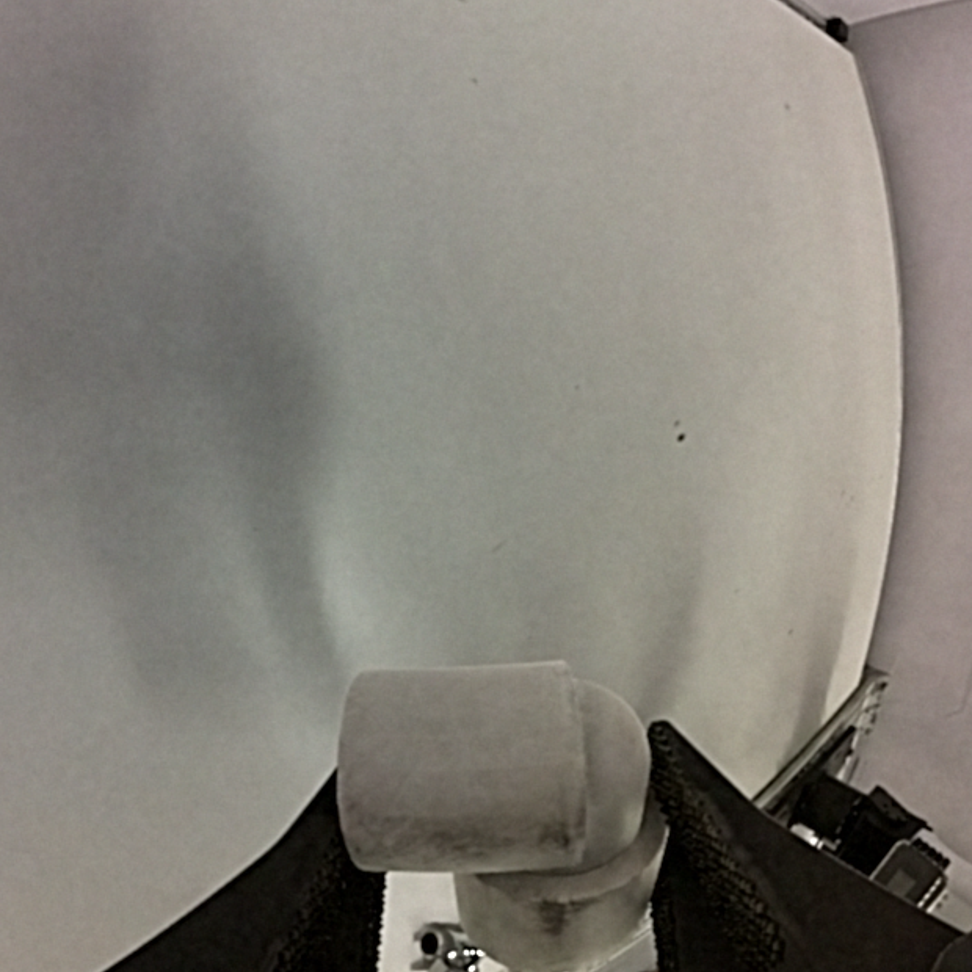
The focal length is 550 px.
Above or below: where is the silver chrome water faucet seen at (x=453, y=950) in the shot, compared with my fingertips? below
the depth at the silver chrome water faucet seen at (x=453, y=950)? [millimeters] 221
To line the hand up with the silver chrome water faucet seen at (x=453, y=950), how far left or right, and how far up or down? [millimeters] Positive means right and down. [-9, 275]
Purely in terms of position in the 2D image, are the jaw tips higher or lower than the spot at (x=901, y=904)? higher
